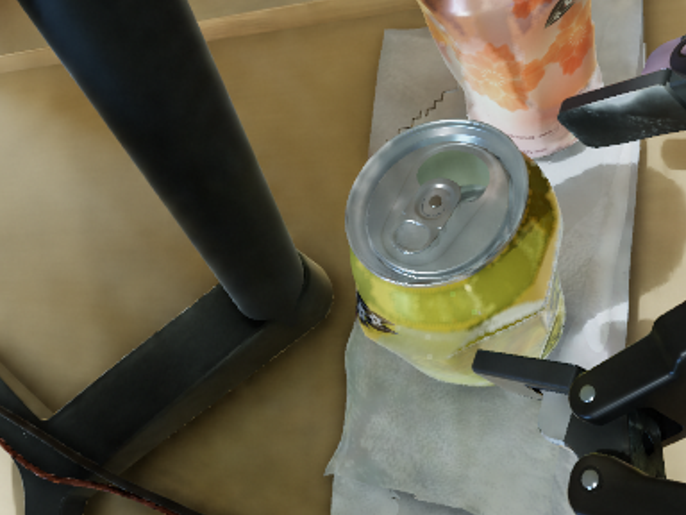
the yellow can at (420, 226) camera range	16.0 cm
camera-to-surface at (156, 505) distance	27.5 cm
nearer item, the dark cable at (20, 422) vs the surface at (309, 59)	the dark cable at (20, 422)
depth reading for the surface at (656, 95)	15.9 cm
